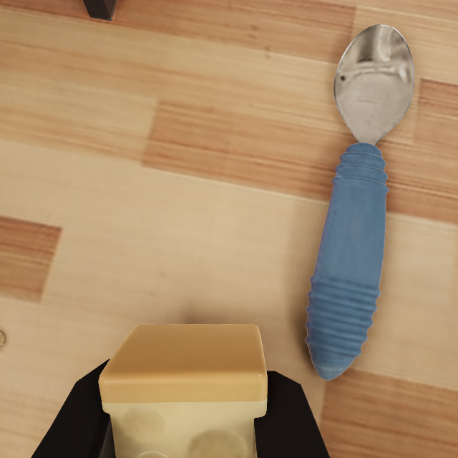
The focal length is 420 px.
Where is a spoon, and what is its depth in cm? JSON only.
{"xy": [352, 232], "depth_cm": 13.9}
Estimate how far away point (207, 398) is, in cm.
9.1
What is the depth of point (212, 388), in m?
0.09
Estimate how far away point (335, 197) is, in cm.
14.6
